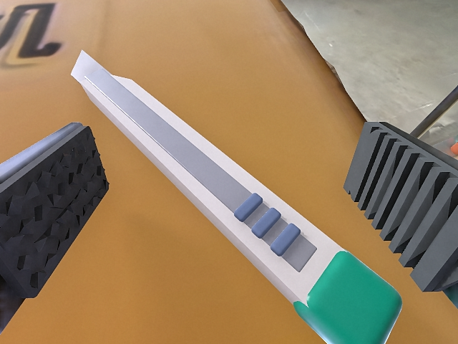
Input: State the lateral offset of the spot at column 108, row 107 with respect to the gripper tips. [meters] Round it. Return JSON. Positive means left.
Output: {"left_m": 0.05}
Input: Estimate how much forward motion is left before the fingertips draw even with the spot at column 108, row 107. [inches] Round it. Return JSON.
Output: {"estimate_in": 1}
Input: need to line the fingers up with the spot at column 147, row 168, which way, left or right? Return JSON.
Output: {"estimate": "left"}
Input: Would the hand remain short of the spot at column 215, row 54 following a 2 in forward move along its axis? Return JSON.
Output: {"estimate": true}
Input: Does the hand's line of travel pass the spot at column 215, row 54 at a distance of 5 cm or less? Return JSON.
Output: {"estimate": true}
